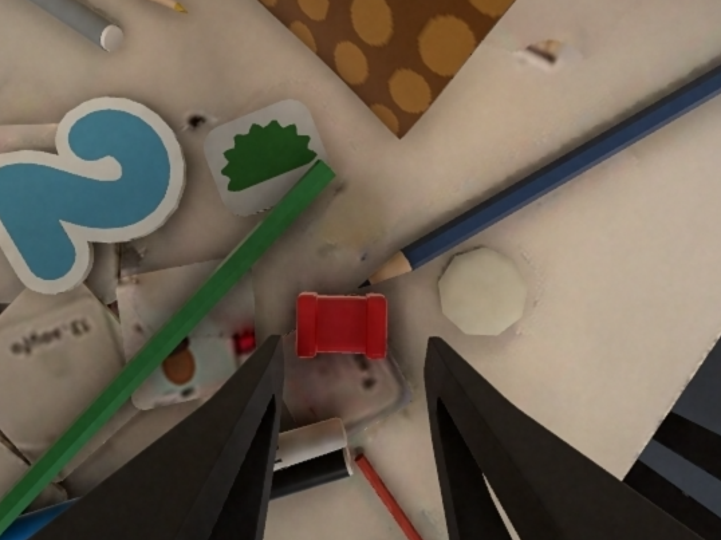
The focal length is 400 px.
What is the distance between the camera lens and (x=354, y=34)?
10.0cm

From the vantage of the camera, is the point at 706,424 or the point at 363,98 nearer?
the point at 363,98

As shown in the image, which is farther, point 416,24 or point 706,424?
point 706,424

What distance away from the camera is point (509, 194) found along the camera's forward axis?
0.402 feet

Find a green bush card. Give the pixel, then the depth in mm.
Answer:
[267, 169], 122 mm

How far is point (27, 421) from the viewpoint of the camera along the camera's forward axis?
0.393ft

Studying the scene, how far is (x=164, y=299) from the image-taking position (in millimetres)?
120

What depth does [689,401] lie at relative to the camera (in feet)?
2.72

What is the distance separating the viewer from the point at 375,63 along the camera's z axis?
10.4 cm

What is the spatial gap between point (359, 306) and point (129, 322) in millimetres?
71

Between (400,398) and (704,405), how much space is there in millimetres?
963

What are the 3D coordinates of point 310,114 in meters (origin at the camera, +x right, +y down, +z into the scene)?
(-0.016, -0.050, 0.122)

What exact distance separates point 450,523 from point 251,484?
0.142ft

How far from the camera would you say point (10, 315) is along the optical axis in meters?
0.12

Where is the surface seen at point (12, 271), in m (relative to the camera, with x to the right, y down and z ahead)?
(-0.112, 0.000, 0.120)

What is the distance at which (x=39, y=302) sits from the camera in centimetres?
11.7

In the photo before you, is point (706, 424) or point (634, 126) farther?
point (706, 424)

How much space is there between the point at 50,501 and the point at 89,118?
121 millimetres
